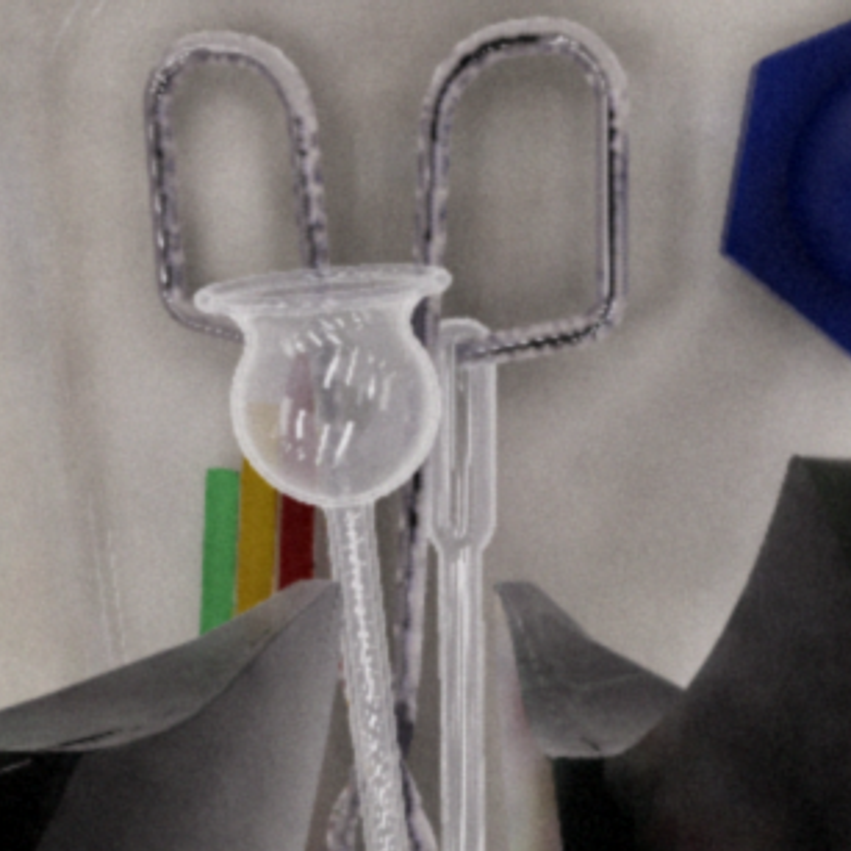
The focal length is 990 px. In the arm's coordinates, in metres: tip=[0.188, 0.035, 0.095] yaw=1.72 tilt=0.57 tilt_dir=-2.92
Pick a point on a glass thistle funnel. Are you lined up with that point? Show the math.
Glass thistle funnel: pixel (353, 431)
Going straight down, the gripper lands at: (443, 506)
Offset right in the picture ≈ -0.009 m
Offset up in the picture ≈ 0.018 m
Picture right, in the arm's axes = (cos(yaw), sin(yaw)) = (cos(1.72), sin(1.72)) = (-0.149, 0.989)
Picture up, in the arm's axes = (-sin(yaw), cos(yaw)) = (-0.989, -0.149)
Move = offset right · picture right + offset up · picture up = -0.009 · (-0.149, 0.989) + 0.018 · (-0.989, -0.149) = (-0.016, -0.012) m
Target = tip + move = (0.188, 0.035) + (-0.016, -0.012) = (0.172, 0.023) m
Distance to move = √((-0.016)² + (-0.012)²) = 0.02000 m
Lined up (within 0.02 m)? 0.02000 ≥ 0.02, so no
